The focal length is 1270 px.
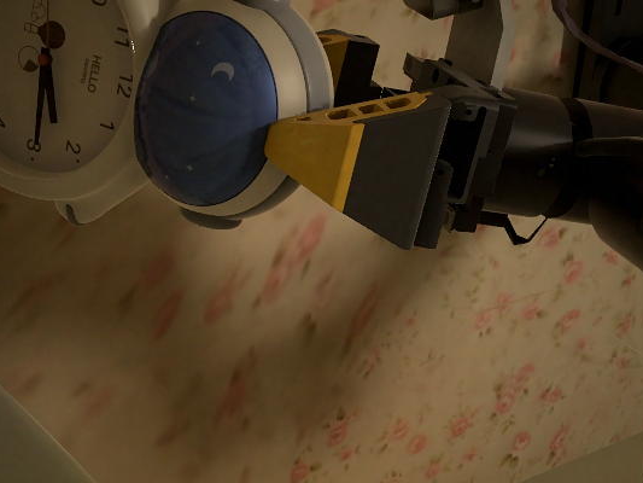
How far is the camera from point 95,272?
0.731m

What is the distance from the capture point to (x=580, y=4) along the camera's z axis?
896 mm

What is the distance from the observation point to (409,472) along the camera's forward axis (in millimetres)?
965

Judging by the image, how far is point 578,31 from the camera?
2.024 ft

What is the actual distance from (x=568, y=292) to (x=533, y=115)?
18.42 inches

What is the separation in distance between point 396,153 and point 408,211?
25mm

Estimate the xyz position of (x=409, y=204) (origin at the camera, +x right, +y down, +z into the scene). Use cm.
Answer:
(3.4, -1.4, 49.4)

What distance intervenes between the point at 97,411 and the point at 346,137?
13.62 inches

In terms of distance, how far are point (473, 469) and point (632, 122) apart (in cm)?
49.4

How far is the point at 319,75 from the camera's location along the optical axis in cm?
50.8

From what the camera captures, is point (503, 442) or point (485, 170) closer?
point (485, 170)

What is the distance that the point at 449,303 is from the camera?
92.6 centimetres

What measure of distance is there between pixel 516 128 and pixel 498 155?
0.034m

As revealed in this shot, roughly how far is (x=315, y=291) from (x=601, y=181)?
32.7cm

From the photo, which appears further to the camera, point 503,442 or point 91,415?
point 503,442

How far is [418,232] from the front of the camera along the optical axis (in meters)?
0.507

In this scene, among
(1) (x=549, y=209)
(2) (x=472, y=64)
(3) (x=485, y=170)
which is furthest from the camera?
(1) (x=549, y=209)

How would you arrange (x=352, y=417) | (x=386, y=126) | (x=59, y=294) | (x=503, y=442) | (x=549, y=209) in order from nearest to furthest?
(x=386, y=126)
(x=549, y=209)
(x=59, y=294)
(x=352, y=417)
(x=503, y=442)

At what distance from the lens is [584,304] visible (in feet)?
3.349

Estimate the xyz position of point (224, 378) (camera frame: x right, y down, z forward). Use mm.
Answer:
(-62, 88, 813)

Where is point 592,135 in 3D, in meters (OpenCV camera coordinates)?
(0.121, -0.047, 0.565)

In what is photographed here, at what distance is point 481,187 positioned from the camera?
52.5 centimetres

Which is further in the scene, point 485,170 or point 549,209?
point 549,209
